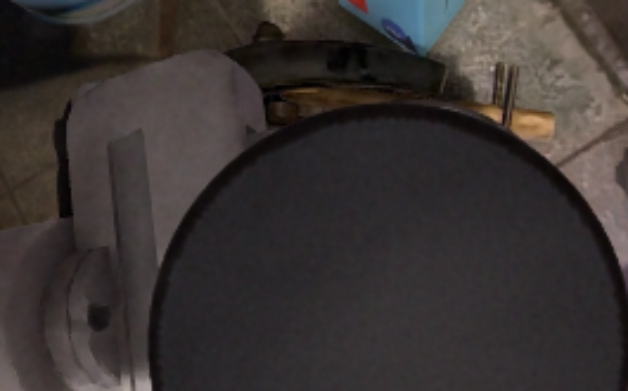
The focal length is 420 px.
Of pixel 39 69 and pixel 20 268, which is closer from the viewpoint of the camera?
pixel 20 268

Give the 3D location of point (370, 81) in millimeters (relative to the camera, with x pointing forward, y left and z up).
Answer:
(427, -64, 113)

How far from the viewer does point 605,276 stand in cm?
5.9

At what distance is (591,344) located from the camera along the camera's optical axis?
0.059 m

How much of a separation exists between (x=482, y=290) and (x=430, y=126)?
27mm

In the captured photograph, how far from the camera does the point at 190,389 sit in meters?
0.072

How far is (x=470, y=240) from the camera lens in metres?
0.063

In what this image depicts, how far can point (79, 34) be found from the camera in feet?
1.816

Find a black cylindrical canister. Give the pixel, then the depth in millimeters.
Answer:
[377, 325], 66 millimeters

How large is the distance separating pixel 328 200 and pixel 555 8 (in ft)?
1.541

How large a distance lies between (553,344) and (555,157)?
15.54 inches

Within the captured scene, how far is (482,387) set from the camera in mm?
63

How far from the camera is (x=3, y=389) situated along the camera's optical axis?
158 mm

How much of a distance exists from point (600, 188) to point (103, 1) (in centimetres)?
57.0

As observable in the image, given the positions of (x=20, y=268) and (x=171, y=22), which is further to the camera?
(x=171, y=22)

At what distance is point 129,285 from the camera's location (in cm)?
18.0

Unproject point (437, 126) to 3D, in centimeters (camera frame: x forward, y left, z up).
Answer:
(6.5, -2.0, 1.1)

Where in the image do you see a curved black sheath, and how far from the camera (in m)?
(292, 60), 0.432 m

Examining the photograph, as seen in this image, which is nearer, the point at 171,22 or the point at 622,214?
the point at 622,214
